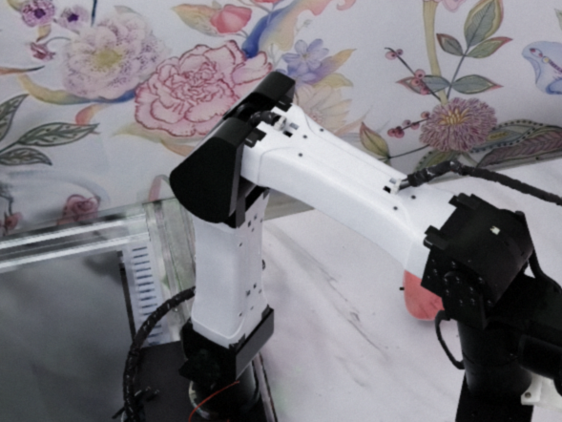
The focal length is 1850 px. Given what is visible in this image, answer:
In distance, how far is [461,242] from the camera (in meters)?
1.473

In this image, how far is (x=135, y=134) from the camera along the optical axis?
2063 millimetres

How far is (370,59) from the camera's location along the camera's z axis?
6.723ft

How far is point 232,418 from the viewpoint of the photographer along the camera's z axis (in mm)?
1877

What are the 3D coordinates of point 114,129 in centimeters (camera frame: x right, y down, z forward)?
(-18.6, -9.1, 205.1)

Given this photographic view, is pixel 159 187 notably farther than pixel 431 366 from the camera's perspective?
Yes

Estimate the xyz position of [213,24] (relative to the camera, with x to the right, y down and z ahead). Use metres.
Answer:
(-0.072, -0.200, 1.974)

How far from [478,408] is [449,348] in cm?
35.5

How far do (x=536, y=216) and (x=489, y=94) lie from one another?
0.514 ft

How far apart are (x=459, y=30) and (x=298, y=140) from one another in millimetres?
570

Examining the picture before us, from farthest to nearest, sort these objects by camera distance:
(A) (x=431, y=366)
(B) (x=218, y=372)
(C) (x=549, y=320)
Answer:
(A) (x=431, y=366) > (B) (x=218, y=372) > (C) (x=549, y=320)

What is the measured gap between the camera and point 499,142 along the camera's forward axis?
2.172m

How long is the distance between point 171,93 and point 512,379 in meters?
0.627

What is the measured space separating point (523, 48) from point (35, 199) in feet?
1.894

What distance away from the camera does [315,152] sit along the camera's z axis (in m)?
1.515

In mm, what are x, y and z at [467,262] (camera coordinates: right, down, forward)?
(147, 40, 1462)

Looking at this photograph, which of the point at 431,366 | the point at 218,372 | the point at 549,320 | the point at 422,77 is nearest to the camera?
the point at 549,320

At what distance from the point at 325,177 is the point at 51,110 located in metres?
0.589

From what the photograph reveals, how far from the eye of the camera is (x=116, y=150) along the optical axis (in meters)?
2.074

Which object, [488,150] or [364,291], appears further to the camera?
[488,150]

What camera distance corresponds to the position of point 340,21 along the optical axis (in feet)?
6.570

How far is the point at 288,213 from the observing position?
2100mm
